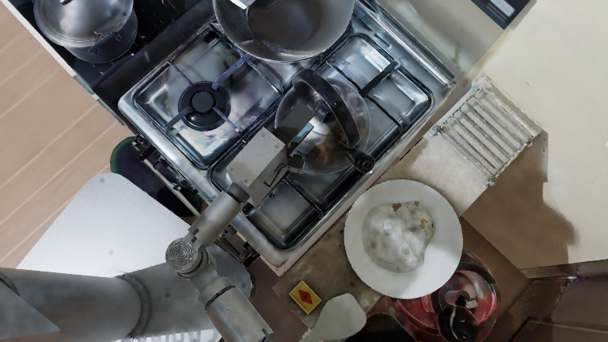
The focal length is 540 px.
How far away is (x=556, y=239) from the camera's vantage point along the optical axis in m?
1.43

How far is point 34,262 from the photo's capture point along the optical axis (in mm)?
1400

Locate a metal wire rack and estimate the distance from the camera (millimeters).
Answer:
(489, 180), 1037 millimeters

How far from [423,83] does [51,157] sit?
4.487ft

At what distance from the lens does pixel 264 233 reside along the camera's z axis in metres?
1.08

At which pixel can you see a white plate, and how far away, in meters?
(437,275), 1.008 meters

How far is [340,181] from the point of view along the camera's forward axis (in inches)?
44.44

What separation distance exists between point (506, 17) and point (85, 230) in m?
1.13

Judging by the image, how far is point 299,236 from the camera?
1.09 metres

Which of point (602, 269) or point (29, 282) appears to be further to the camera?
point (602, 269)

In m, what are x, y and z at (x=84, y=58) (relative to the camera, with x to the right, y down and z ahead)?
(-0.438, -0.225, 1.078)

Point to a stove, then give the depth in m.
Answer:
(171, 122), 1.104 m

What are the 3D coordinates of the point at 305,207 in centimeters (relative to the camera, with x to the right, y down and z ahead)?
(0.4, 7.5, 112.0)

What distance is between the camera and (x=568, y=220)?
1.30 m

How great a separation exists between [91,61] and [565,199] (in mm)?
1079

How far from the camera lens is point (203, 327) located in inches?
53.76

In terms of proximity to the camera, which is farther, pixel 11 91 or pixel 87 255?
pixel 11 91

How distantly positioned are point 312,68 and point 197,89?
0.25 metres

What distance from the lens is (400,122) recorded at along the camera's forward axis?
116.1cm

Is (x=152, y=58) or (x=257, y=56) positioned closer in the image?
(x=257, y=56)
